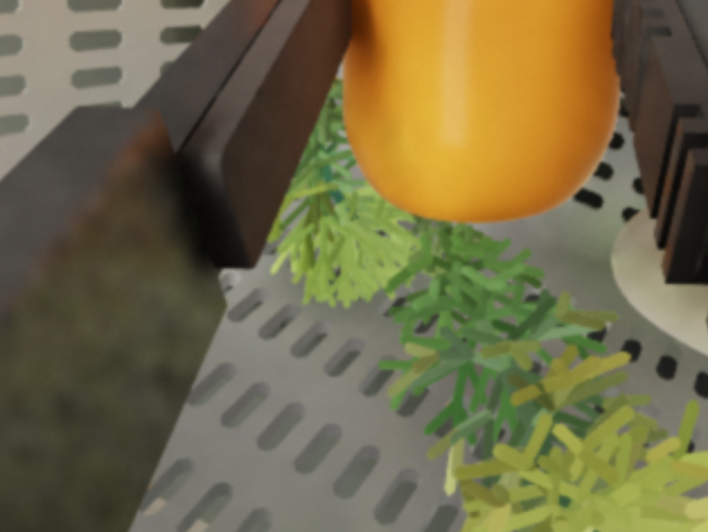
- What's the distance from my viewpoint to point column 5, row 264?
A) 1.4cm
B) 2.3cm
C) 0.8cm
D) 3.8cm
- D
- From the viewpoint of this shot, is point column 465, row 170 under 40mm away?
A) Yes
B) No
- B
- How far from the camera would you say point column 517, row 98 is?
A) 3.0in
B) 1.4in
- A
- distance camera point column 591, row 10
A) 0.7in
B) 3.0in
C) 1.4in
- B
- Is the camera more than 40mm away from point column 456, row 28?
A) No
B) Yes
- B
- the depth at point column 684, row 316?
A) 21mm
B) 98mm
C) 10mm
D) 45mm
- B
